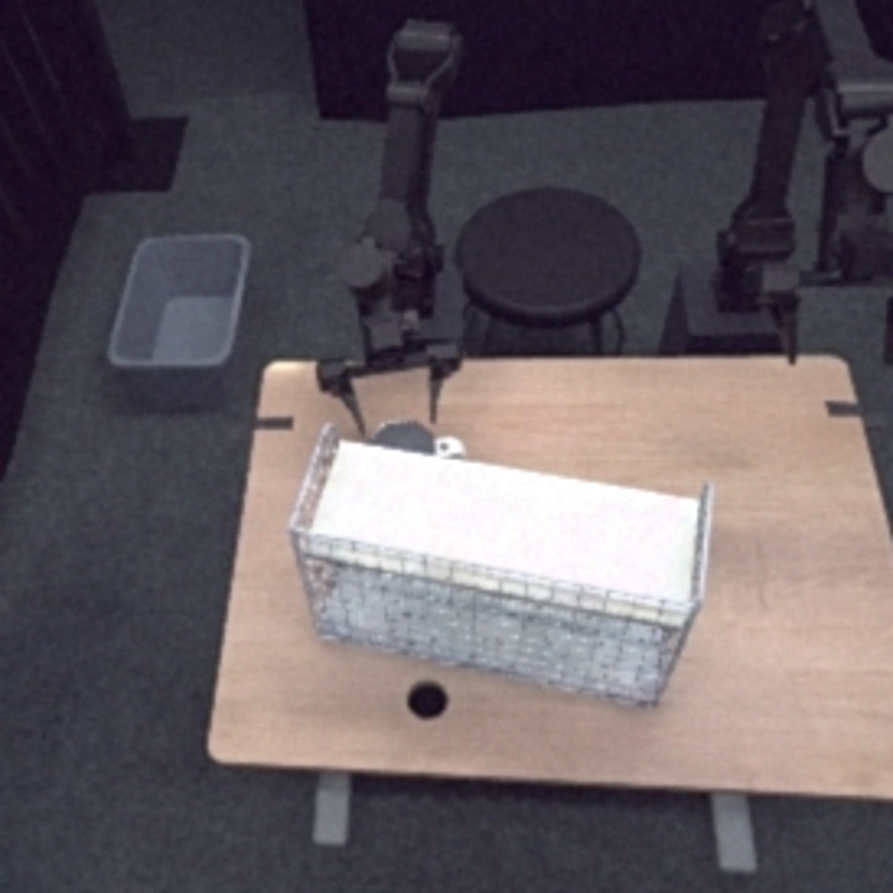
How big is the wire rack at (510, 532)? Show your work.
Physical size ≈ 41.3 cm
Edges: (290, 536), (703, 600)
Apparent size = √((703 − 290)² + (600 − 536)²) = 418 px
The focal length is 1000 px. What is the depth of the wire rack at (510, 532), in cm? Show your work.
Distance = focal length × physical size / apparent size = 1000 × 41.3 / 418 = 98.8 cm
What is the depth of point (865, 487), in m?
1.24
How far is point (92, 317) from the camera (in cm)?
251.5
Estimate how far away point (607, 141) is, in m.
2.63
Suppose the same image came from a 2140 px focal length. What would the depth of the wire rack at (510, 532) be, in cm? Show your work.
Distance = focal length × physical size / apparent size = 2140 × 41.3 / 418 = 211.4 cm
